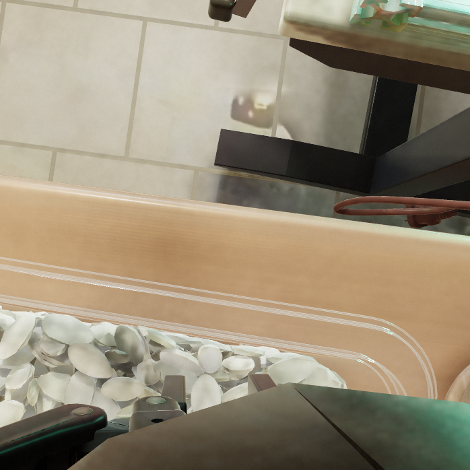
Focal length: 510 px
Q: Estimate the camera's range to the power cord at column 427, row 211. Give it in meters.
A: 0.437 m.
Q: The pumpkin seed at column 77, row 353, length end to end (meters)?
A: 0.018 m.
